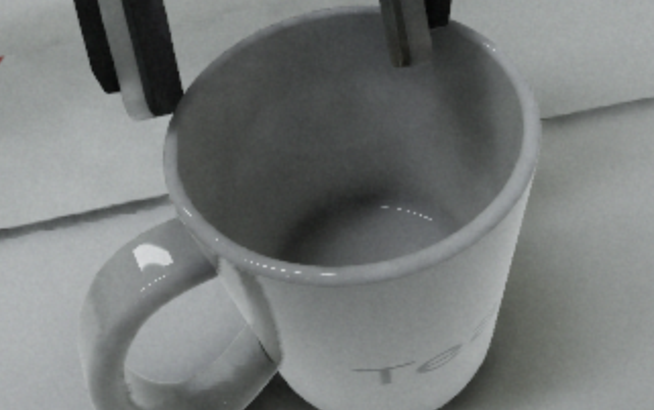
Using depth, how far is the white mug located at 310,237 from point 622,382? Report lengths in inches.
4.3 inches
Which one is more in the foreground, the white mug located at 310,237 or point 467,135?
Point 467,135
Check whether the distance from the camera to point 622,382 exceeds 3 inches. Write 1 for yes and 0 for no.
1
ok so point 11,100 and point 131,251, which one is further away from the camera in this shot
Point 11,100
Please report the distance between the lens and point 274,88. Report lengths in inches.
5.5 inches
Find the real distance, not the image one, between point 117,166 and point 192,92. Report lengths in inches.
5.4 inches
